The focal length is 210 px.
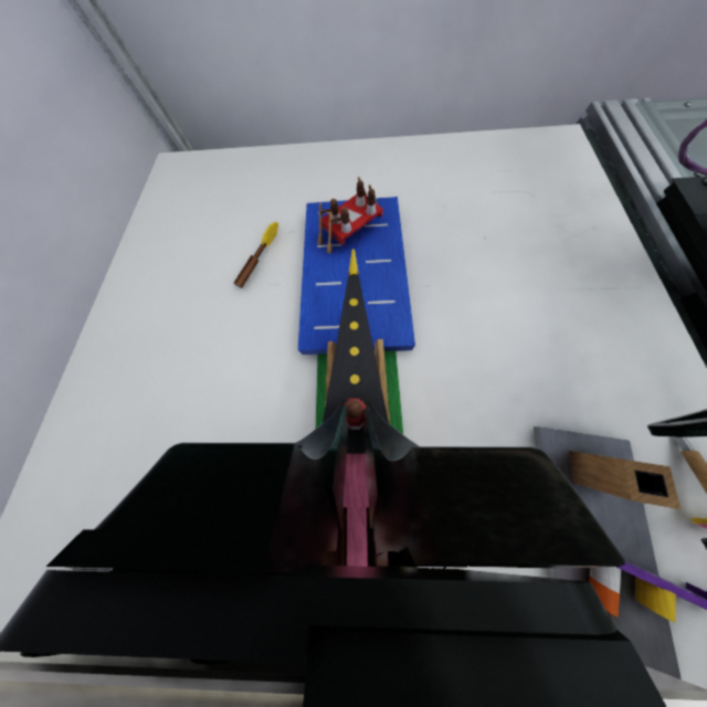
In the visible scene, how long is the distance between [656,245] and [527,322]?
22.0cm

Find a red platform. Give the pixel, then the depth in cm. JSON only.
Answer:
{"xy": [347, 220], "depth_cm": 22.3}

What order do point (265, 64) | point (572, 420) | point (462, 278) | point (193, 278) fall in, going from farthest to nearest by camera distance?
point (265, 64)
point (193, 278)
point (462, 278)
point (572, 420)

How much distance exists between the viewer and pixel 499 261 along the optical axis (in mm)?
262

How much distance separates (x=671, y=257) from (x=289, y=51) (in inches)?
22.77

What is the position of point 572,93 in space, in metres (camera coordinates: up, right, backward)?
(0.419, 0.353, -0.334)

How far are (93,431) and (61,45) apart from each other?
0.469 meters

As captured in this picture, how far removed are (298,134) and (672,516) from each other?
696mm

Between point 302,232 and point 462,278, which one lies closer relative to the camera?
point 462,278

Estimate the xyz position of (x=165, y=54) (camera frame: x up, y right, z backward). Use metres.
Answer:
(0.438, -0.276, -0.304)

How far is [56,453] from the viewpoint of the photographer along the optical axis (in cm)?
22.0

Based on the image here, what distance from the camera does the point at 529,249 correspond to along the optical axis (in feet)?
0.869

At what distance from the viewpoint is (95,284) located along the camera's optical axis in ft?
0.941

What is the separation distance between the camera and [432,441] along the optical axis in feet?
0.670

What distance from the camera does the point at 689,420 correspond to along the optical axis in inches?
3.38

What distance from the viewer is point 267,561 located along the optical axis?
0.067ft

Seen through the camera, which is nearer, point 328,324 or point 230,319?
point 328,324

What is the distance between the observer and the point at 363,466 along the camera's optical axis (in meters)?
0.140
